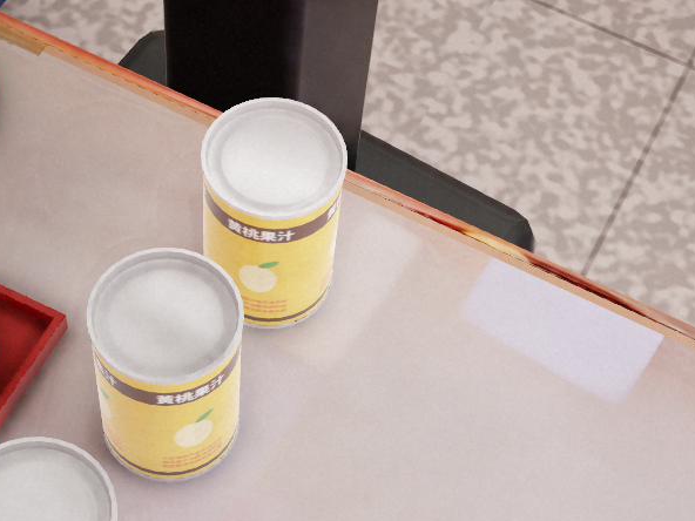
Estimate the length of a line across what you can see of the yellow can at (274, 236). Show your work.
Real size ≈ 10.9 cm
Edge pixels: (274, 97), (274, 328)
Size in the image = 328 - 97 = 231 px
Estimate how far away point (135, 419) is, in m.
0.64
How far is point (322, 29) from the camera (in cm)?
145.3
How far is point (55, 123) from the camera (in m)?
0.78
